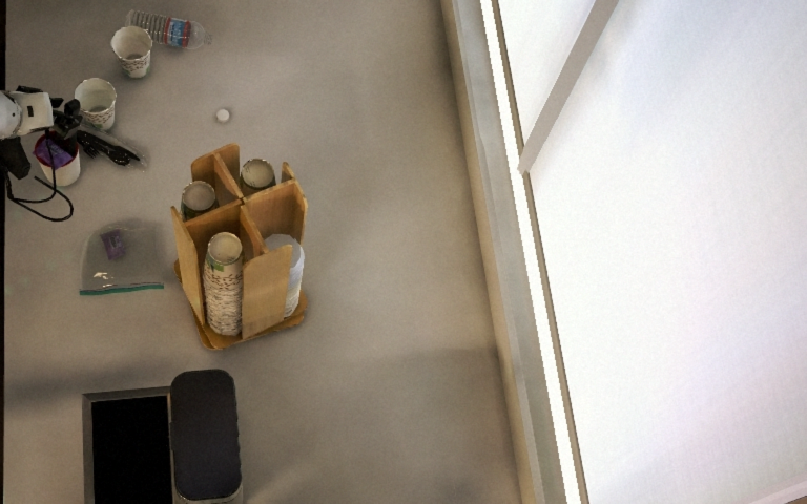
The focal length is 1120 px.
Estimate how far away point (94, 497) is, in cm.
220.7
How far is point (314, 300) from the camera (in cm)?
241.7
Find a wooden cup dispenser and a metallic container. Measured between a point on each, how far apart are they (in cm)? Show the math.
Wooden cup dispenser: pixel (267, 227), depth ≈ 214.0 cm
Metallic container: pixel (209, 454), depth ≈ 205.0 cm
Difference in the image plane ≈ 42.7 cm
Depth difference = 214.0 - 205.0 = 9.0 cm
Total distance = √(difference in the image plane² + depth difference²) = √(42.7² + 9.0²) = 43.6 cm
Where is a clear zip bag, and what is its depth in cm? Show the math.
Pixel: (135, 253)
Edge pixels: (79, 262), (157, 254)
Span in the image = √((157 - 79)² + (262 - 254)²) = 78 px
Physical span ≈ 16.1 cm
Distance from the camera = focal length · physical span / span in the image = 1120 · 16.1 / 78 = 231.2 cm
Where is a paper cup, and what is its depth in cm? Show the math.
Pixel: (98, 111)
Edge pixels: (87, 79), (111, 128)
Span in the image = √((111 - 87)² + (128 - 79)²) = 55 px
Physical span ≈ 12.5 cm
Distance from the camera = focal length · physical span / span in the image = 1120 · 12.5 / 55 = 254.5 cm
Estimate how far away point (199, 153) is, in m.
2.51
